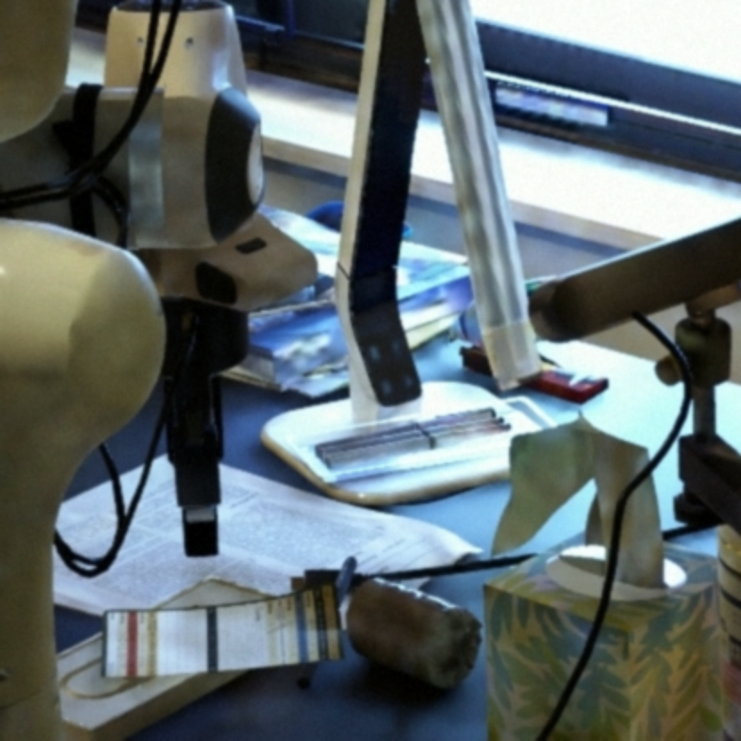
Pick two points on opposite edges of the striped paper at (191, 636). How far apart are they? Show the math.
True span: about 15.0 cm
Edge pixels: (102, 646), (340, 620)
Span in the image = sqrt((340 - 102)^2 + (646 - 620)^2) = 239 px
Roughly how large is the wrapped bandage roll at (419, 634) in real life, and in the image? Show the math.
True span: about 8.6 cm
Edge pixels: (348, 607), (476, 656)
Span in the image = sqrt((476 - 348)^2 + (656 - 607)^2) = 137 px
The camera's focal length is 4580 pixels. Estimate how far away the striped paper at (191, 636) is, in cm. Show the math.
Depth = focal length * true span / span in the image = 4580 * 15.0 / 239 = 287.4 cm
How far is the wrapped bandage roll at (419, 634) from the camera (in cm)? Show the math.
Depth = focal length * true span / span in the image = 4580 * 8.6 / 137 = 287.5 cm
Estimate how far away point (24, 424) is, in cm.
222.2
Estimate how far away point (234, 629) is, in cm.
287.7
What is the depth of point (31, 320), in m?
2.203
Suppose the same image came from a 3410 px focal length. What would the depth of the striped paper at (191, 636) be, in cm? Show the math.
Depth = focal length * true span / span in the image = 3410 * 15.0 / 239 = 214.0 cm
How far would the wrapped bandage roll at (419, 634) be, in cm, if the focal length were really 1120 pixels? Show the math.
Depth = focal length * true span / span in the image = 1120 * 8.6 / 137 = 70.3 cm
